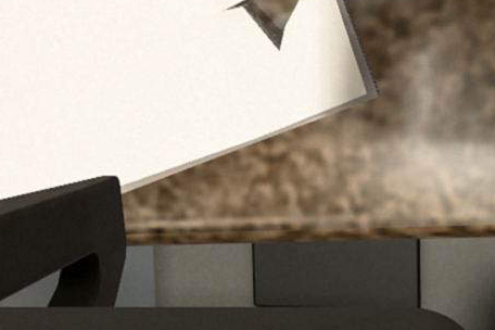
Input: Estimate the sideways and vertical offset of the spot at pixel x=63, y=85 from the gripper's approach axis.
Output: The alignment correction needed for the spot at pixel x=63, y=85 in the tool frame is 13.6 centimetres left and 7.3 centimetres down.
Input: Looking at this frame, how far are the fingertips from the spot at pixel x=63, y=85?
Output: Distance from the fingertips to the spot at pixel x=63, y=85: 28.6 centimetres.
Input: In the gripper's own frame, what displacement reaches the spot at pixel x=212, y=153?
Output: Using the gripper's own axes, the move from the fingertips to the spot at pixel x=212, y=153 is 6.9 centimetres left, 9.3 centimetres down and 21.4 centimetres forward.
